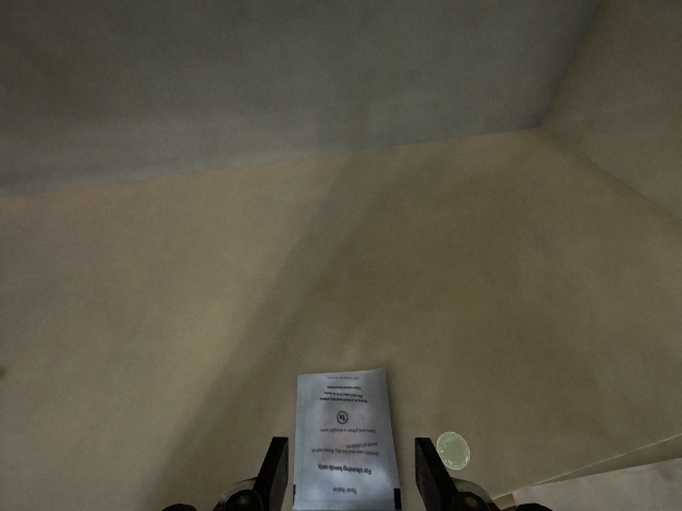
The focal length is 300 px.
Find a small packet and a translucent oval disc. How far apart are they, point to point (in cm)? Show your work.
Small packet: pixel (328, 473), depth ≈ 17.6 cm
Translucent oval disc: pixel (448, 446), depth ≈ 18.1 cm
Gap across the image ≈ 7.4 cm
Depth gap = 18.1 − 17.6 = 0.5 cm
Straight-line distance = √(gap across the image² + depth gap²) = √(7.4² + 0.5²) = 7.4 cm
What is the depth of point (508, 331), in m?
0.24
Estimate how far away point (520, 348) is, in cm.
23.1
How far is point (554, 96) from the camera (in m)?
0.44
